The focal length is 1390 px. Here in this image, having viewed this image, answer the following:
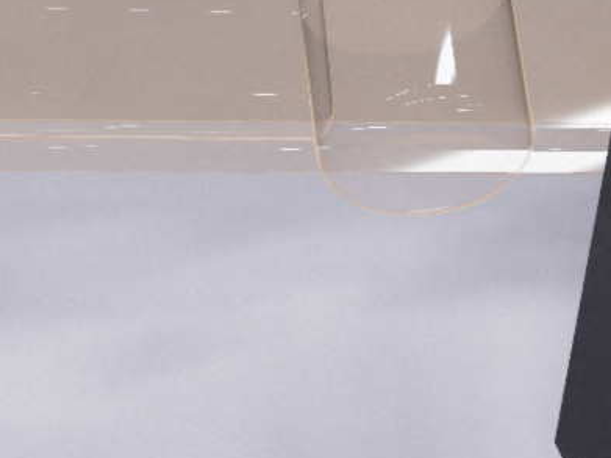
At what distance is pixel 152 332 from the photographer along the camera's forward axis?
0.354ft

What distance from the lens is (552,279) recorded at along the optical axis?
11.5cm

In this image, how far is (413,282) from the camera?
0.372ft

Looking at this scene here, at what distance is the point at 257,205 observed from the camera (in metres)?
0.12

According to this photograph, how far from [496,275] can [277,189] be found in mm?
19

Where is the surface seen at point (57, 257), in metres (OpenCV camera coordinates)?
(-0.020, 0.002, 0.110)

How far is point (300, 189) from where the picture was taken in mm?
117

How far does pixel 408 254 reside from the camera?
115 mm

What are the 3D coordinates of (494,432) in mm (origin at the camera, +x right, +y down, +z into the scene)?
(14, 15, 107)

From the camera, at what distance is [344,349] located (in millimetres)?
109

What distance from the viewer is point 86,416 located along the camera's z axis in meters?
0.10

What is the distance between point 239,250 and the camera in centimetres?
11.3

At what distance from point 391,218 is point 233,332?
0.02 metres

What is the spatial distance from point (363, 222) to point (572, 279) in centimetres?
1.7

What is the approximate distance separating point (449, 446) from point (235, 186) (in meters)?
0.03

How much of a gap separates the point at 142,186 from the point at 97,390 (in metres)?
0.02

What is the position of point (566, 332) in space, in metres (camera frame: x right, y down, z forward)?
(0.020, 0.008, 0.113)
